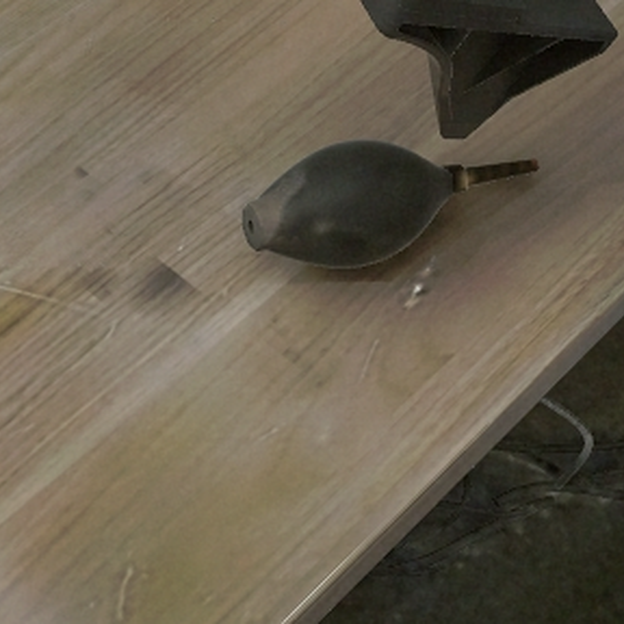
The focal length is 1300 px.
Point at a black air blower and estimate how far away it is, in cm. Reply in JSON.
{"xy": [378, 180], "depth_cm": 52.3}
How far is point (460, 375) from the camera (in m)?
0.527
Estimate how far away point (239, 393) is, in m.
0.527
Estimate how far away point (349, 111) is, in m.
0.615
